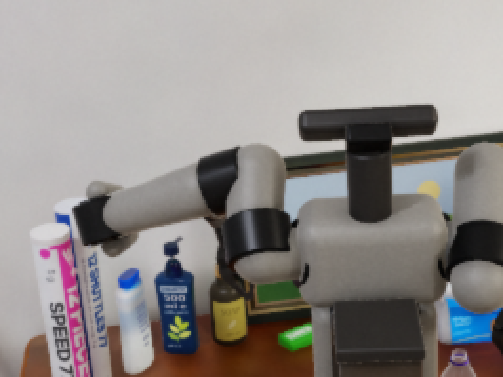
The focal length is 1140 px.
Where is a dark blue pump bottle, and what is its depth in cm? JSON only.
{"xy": [176, 320], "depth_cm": 223.3}
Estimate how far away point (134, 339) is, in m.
2.188
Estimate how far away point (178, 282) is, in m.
2.198
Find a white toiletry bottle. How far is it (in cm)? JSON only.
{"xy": [134, 353], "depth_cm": 219.8}
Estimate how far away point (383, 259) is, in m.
1.504
